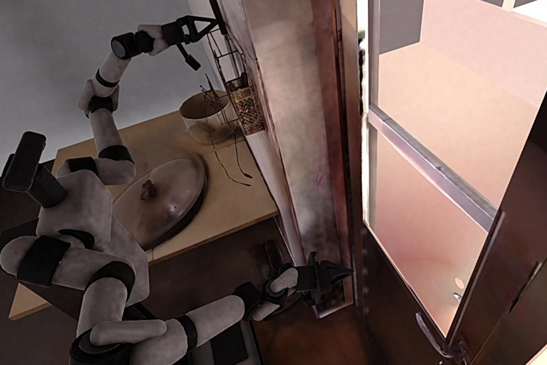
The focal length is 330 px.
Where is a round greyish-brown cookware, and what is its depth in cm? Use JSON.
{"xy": [175, 227], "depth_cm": 157.5}
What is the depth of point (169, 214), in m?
1.588
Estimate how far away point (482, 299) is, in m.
0.597
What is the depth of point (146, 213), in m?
1.576
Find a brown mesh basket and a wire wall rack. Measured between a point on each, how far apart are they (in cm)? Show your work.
Brown mesh basket: at (247, 126), depth ≈ 91.7 cm
Wire wall rack: at (216, 98), depth ≈ 93.9 cm
Gap in the image plane ≈ 12.1 cm
Depth gap = 93.9 - 91.7 = 2.2 cm
Distance = √(gap in the image plane² + depth gap²) = √(12.1² + 2.2²) = 12.3 cm
